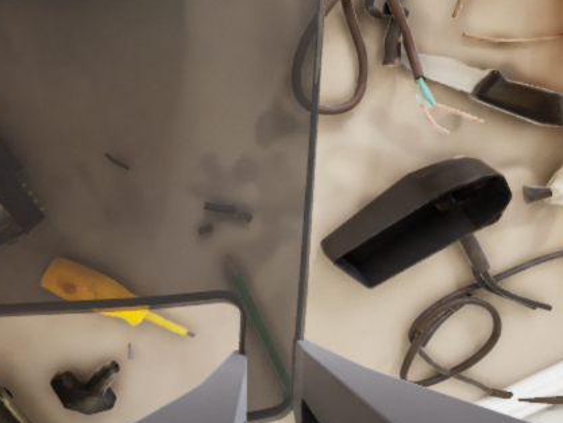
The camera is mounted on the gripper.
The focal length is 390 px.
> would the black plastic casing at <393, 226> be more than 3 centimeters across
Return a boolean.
true
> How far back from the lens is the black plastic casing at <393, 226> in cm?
Seen from the camera, the black plastic casing at <393, 226> lies at a depth of 28.8 centimeters.
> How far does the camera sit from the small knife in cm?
In this image, the depth of the small knife is roughly 24.8 centimeters.
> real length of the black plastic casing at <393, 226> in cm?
The span of the black plastic casing at <393, 226> along its longest direction is 11.7 centimeters.
